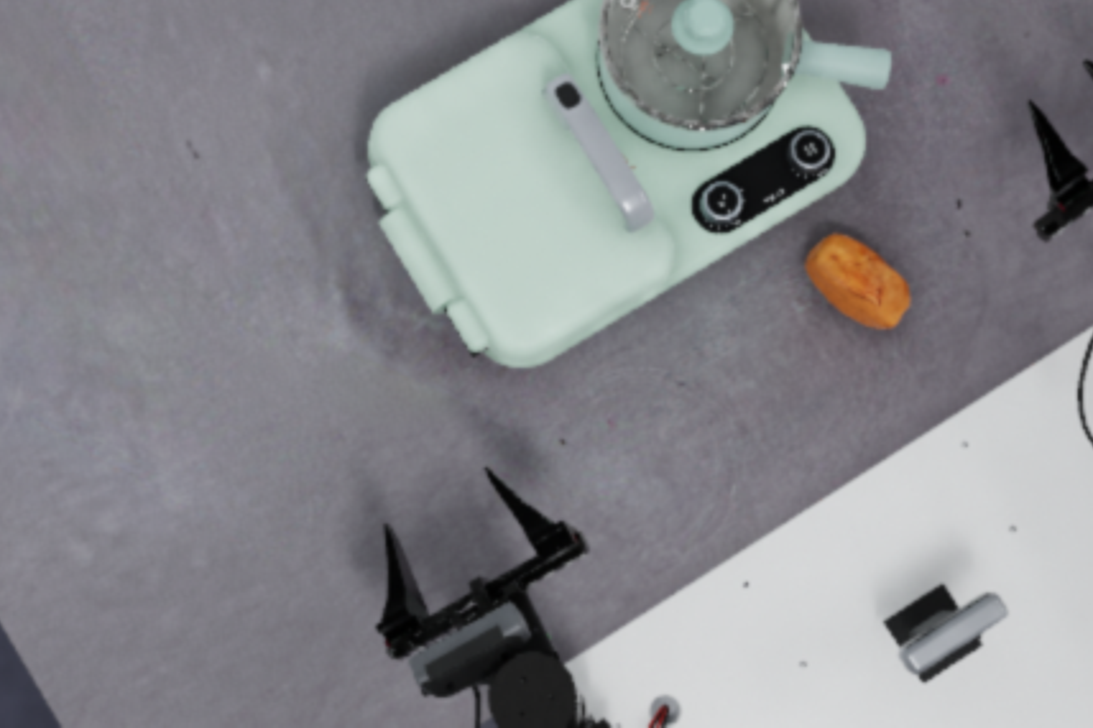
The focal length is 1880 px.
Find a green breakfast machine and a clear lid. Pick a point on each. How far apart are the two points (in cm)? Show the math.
Green breakfast machine: pixel (560, 192), depth ~ 152.9 cm
Clear lid: pixel (667, 54), depth ~ 147.7 cm
Gap in the image plane ~ 13.5 cm
Depth gap = 152.9 - 147.7 = 5.2 cm
Straight-line distance = sqrt(gap in the image plane**2 + depth gap**2) = sqrt(13.5**2 + 5.2**2) = 14.5 cm
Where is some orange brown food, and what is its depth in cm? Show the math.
Position in the image: (861, 300)
Edges: (818, 242), (898, 322)
Apparent size = sqrt((898 - 818)**2 + (322 - 242)**2) = 113 px
Physical size ~ 9.4 cm
Distance from the camera = focal length * physical size / apparent size = 1880 * 9.4 / 113 = 156.4 cm
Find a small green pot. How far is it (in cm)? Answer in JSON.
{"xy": [861, 60], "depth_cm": 151.1}
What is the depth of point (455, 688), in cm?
134.1
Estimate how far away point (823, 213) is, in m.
1.618
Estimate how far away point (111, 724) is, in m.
1.549
